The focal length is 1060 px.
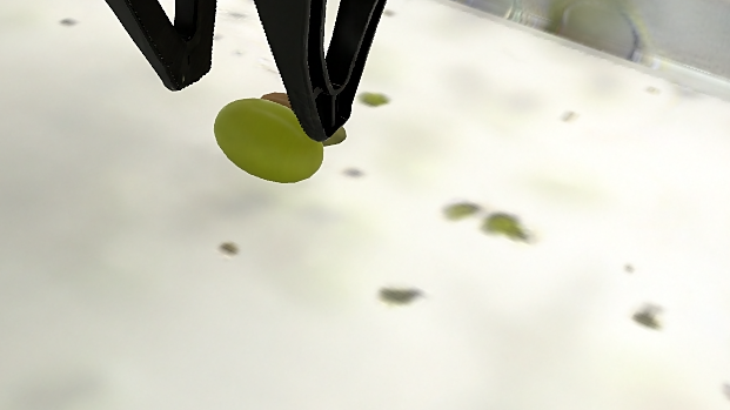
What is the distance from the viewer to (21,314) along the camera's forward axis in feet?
0.767

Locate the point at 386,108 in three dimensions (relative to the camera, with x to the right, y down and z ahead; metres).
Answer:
(0.006, -0.028, 0.310)

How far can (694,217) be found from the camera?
0.914 feet

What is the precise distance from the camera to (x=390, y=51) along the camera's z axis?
33.7cm

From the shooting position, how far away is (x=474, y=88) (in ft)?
1.056

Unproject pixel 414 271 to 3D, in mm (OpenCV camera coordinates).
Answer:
(12, 16, 254)

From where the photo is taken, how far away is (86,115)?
0.975 feet

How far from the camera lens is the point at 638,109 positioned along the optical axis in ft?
1.044

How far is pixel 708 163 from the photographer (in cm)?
29.8

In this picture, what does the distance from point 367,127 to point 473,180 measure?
0.119ft

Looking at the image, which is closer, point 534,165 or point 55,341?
point 55,341

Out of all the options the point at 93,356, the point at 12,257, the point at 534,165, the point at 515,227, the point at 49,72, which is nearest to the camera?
the point at 93,356

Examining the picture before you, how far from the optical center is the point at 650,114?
1.039ft

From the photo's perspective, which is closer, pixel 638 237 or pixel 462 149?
pixel 638 237

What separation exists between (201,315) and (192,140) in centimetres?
6.9

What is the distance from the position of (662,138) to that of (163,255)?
14.8cm

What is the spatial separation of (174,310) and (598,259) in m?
0.104
